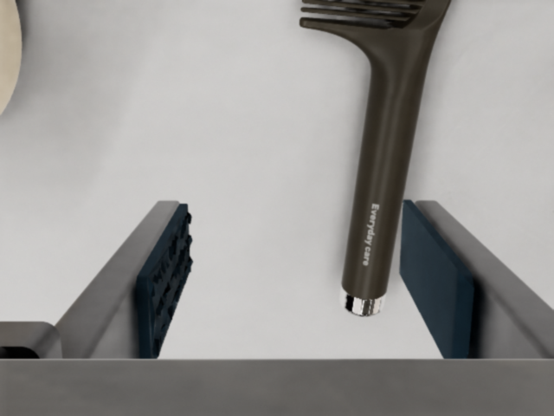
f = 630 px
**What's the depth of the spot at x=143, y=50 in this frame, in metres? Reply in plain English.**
Looking through the camera, the spot at x=143, y=50 is about 0.227 meters away.

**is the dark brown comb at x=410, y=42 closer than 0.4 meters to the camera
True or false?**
true

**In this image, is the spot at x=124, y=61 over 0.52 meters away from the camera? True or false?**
false

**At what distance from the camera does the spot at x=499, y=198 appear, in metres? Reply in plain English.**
In camera coordinates, the spot at x=499, y=198 has a depth of 0.245 meters.

